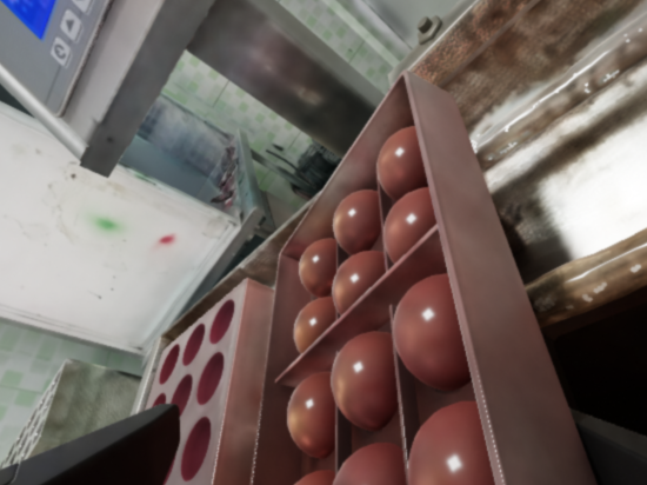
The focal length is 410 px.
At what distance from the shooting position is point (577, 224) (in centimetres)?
17.3

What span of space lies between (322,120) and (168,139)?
134.1 cm

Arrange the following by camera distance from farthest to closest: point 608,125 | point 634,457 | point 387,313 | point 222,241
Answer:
point 222,241 > point 608,125 > point 387,313 > point 634,457

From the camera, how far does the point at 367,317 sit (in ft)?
0.49

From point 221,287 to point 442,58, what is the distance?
0.776ft

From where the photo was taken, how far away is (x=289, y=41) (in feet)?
1.03

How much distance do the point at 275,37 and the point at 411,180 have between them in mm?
216

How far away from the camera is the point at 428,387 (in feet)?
0.40

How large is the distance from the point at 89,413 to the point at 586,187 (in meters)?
0.64

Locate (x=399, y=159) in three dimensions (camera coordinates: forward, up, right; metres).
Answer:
(0.157, 0.032, 0.030)

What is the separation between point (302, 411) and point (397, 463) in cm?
5.5

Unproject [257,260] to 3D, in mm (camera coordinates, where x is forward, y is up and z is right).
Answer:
(312, -14, -50)

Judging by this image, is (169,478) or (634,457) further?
(169,478)

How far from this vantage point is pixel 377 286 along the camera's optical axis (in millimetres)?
136

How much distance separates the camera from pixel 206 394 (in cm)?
25.7

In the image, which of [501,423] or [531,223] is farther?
[531,223]

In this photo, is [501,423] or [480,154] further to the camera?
[480,154]

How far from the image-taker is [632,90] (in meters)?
0.17

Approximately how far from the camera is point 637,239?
0.376 ft

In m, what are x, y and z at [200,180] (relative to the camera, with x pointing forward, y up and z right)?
(1.660, 0.250, -0.491)

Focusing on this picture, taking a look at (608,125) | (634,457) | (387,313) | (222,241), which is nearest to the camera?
(634,457)

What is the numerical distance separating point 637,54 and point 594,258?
0.286 feet

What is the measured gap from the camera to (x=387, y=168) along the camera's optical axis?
0.529 feet
